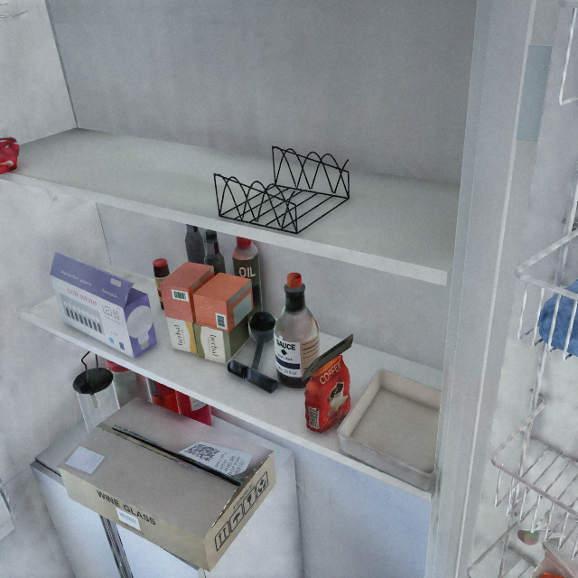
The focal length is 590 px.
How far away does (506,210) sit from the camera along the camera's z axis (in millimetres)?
637

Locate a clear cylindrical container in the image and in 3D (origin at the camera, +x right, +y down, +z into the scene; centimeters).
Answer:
(100,379), at (-51.3, 24.7, 159.4)

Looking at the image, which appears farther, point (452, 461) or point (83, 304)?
point (83, 304)

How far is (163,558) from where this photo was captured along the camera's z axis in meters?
1.378

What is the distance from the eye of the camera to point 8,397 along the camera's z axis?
59.00 inches

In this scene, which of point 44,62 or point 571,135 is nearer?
point 571,135

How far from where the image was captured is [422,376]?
115.0 centimetres

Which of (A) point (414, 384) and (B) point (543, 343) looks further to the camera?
(A) point (414, 384)

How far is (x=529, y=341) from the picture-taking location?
623 mm

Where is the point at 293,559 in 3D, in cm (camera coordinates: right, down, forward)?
(1.5, 80.8, 174.9)

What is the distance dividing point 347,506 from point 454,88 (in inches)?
43.03

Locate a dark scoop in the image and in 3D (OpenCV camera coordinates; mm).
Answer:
(263,334), at (-55, 98, 1259)

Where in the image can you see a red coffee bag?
(324, 371)

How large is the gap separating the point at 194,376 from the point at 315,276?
1.067 ft

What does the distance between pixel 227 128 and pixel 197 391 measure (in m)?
0.535

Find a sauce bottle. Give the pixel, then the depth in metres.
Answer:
(293, 340), 1.086 metres

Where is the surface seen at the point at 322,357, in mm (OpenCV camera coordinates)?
(56, 113, 974)

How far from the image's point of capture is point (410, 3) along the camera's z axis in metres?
0.884

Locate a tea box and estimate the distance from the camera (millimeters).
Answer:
(212, 347), 1215 millimeters

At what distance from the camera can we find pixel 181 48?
3.845ft

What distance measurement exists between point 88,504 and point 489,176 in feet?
4.106

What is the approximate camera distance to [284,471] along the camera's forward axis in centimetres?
155.4

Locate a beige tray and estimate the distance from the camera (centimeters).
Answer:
(410, 422), 103.5 centimeters
